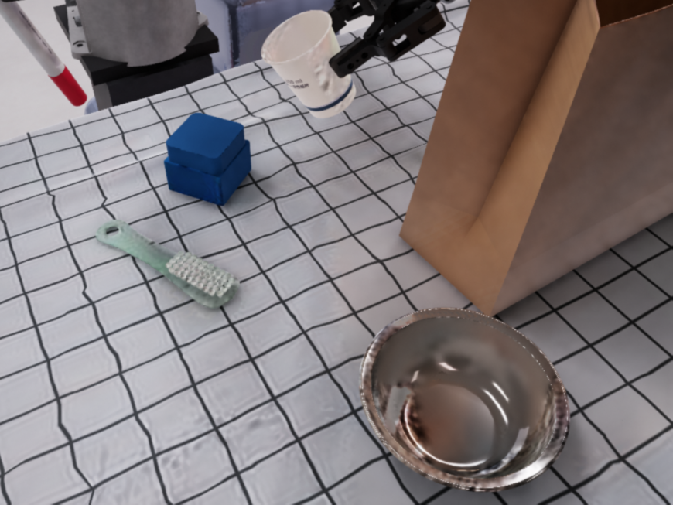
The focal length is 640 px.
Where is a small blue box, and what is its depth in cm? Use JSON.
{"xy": [200, 153], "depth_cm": 59.7}
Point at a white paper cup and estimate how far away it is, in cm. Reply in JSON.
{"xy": [309, 46], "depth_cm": 65.6}
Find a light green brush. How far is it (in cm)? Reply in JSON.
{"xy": [181, 269], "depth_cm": 55.2}
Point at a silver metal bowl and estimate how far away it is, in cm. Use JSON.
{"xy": [445, 426], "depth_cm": 45.2}
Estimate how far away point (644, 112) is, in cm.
42.3
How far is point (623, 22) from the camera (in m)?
0.337
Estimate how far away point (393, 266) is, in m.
0.567
